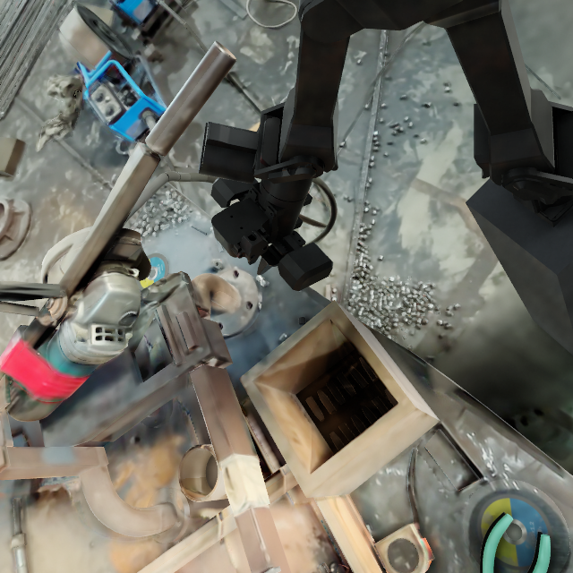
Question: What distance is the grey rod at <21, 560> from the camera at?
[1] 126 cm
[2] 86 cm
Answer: 2

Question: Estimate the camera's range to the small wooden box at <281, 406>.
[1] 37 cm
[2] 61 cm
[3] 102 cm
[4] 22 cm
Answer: 2

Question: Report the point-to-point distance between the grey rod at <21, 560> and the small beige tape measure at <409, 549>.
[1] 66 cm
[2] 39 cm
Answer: 1

